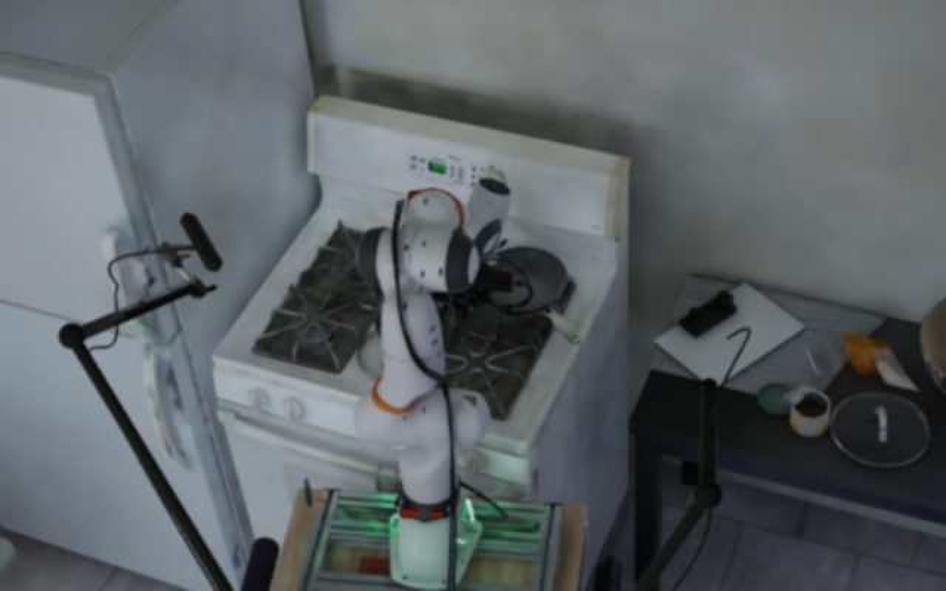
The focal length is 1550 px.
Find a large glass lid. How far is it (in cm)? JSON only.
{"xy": [884, 429], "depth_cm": 333.6}
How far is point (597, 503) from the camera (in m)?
3.931
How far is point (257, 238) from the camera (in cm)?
360.3
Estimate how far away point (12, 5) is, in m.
3.101
